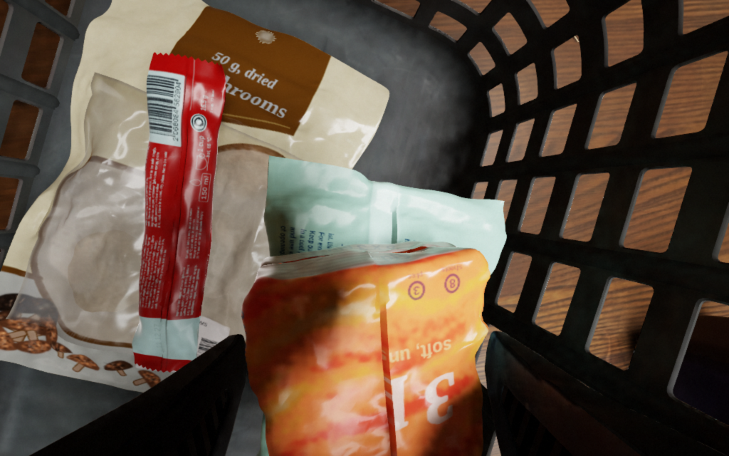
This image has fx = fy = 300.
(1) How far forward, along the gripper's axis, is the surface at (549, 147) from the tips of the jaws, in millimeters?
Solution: 173 millimeters.
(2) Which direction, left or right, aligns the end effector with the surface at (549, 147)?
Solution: Right.
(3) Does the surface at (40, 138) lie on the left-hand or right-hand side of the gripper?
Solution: Left.
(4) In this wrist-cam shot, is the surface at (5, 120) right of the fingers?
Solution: No.
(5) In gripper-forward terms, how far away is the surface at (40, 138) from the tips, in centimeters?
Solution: 8.8 centimeters.
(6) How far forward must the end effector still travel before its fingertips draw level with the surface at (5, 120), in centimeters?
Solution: 7.3 centimeters.
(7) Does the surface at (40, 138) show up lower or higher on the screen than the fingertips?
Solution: Higher.
